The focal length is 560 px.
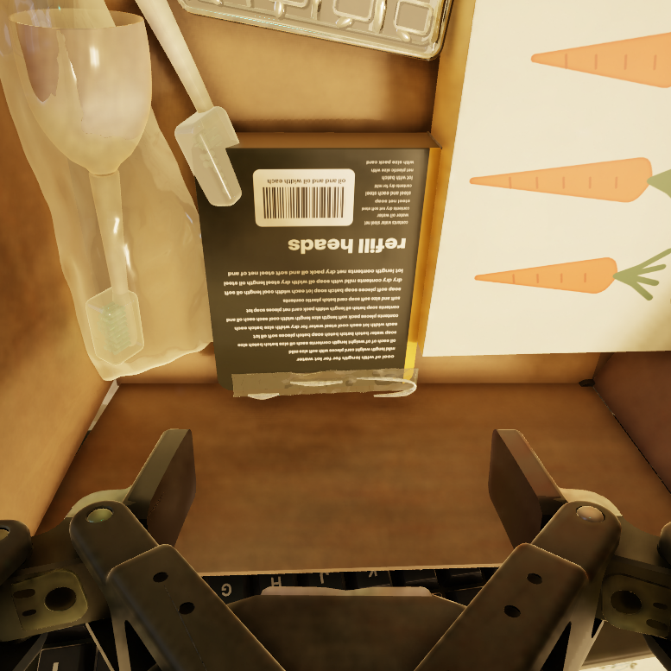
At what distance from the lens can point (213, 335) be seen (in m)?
0.218

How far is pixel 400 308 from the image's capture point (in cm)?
21.9

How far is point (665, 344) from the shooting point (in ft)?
0.744

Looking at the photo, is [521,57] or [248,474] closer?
[521,57]

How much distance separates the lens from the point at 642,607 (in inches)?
4.35

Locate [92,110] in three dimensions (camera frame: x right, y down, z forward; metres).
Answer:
(-0.069, -0.064, 0.157)

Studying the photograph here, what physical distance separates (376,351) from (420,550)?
0.255 ft

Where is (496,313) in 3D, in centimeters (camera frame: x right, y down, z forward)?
(6.1, -0.9, 21.1)

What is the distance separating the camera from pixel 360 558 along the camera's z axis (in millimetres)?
191

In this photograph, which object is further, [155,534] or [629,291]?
[629,291]

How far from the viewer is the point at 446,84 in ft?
0.587

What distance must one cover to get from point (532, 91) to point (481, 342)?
92 mm

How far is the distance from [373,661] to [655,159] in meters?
0.173

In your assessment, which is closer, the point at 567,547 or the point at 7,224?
the point at 567,547

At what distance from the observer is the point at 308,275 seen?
8.15 inches

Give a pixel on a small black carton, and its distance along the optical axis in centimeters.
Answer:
(301, 253), 20.2 centimeters

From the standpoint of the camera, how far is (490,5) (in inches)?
5.93

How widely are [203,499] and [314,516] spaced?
42mm
